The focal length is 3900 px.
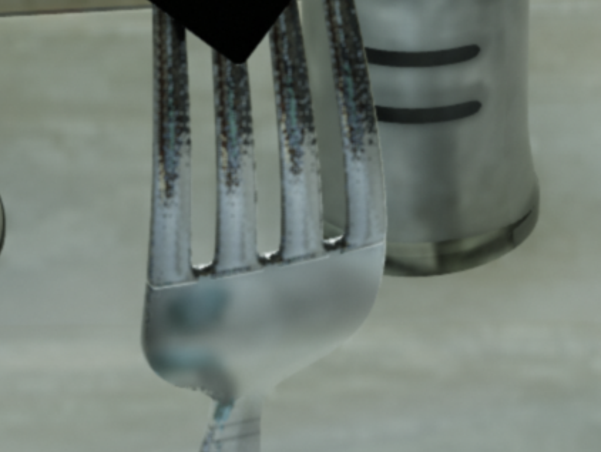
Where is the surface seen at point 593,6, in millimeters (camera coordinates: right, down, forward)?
(57, -42, 754)

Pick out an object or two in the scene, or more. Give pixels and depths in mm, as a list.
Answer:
- fork (294, 320): 419 mm

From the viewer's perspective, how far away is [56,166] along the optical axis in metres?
0.719

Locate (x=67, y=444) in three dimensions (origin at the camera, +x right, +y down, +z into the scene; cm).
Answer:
(-3.9, 3.7, 66.5)

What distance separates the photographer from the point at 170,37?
0.391m

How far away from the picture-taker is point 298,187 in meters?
0.402

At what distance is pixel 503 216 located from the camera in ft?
2.254

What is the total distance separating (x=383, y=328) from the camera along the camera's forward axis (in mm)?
671

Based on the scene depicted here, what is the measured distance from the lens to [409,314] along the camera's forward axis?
0.674 metres

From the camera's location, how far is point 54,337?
0.671 metres

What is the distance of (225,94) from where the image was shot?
1.296 feet

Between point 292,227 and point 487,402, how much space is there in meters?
0.265
